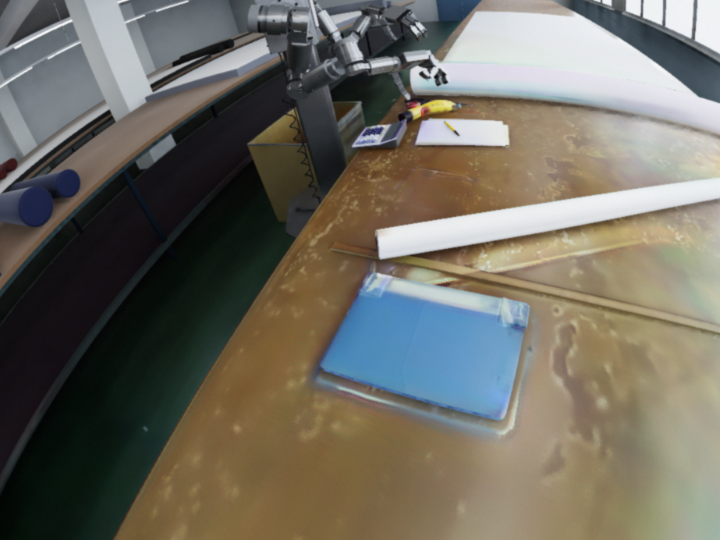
Input: how far is the long white roll at column 469, row 230 from the long thin brown stick at column 711, row 328 in real life
Answer in a sentence.
Output: The estimated distance from the long white roll at column 469, row 230 to the long thin brown stick at column 711, row 328 is 54.3 cm.
Input: Depth check: which is nearer the camera, the white calculator at column 381, row 136 or the blue folder at column 421, row 345? Answer in a sentence.
Output: Comparing the white calculator at column 381, row 136 with the blue folder at column 421, row 345, the nearer to the camera is the blue folder.
Input: Camera distance of the long thin brown stick at column 711, row 328? Answer in a sentence.
Output: The long thin brown stick at column 711, row 328 has a depth from the camera of 44.7 cm.
Input: Is the long white roll at column 469, row 230 in excess of 100 cm from the lens? (yes/no)
Output: No
Input: The spot at column 636, row 250 — depth? Answer in a sentence.
Output: In this image, the depth of the spot at column 636, row 250 is roughly 62.8 cm.
Input: Quick one: depth of the yellow cutter at column 434, row 104? Answer in a sentence.
Output: Judging by eye, the yellow cutter at column 434, row 104 is 124.0 cm from the camera.
Input: Checking: how far is the spot at column 551, row 284 from my camera right now? Answer in a sentence.
Output: The spot at column 551, row 284 appears at a camera distance of 61.9 cm.
